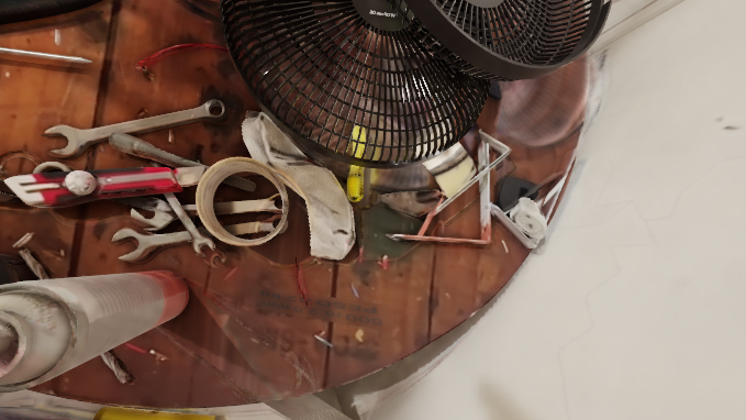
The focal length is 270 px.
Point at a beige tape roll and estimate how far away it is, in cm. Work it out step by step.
Location: (230, 165)
Edge pixels: (242, 157), (242, 246)
Apparent size = 246 - 157 = 89 px
Actual size: about 8.3 cm
Distance from the camera = focal length * actual size / apparent size = 270 * 8.3 / 89 = 25.2 cm
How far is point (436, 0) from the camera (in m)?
0.30
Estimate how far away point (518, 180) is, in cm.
39.0
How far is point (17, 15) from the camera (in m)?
0.26
